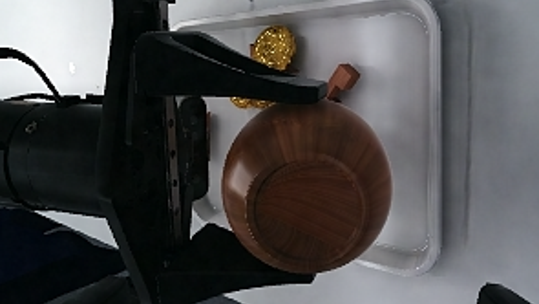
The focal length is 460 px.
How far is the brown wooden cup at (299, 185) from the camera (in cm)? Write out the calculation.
True size ~ 6.9 cm
Opposite edges: (221, 185), (392, 185)
Apparent size = 392 - 221 = 171 px
Distance from the camera = focal length * true size / apparent size = 460 * 6.9 / 171 = 18.6 cm
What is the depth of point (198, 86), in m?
0.189
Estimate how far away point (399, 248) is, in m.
0.311
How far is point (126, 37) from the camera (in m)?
0.199
